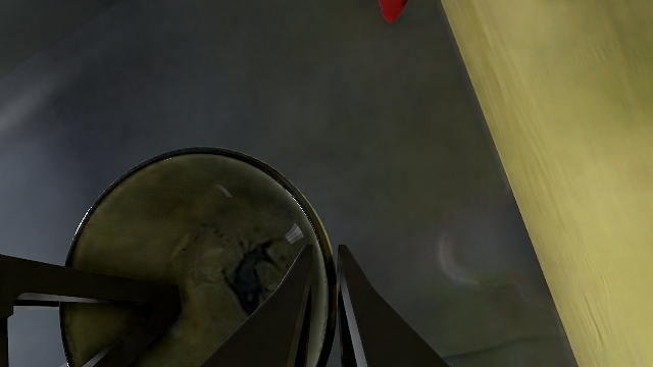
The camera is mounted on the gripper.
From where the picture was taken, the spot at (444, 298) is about 28.3 cm away.
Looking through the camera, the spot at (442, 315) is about 28.0 cm away.
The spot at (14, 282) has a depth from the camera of 8.0 cm.
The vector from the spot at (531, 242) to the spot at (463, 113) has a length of 15.2 cm.
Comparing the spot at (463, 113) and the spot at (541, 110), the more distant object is the spot at (463, 113).
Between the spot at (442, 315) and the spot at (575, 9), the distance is 27.2 cm.
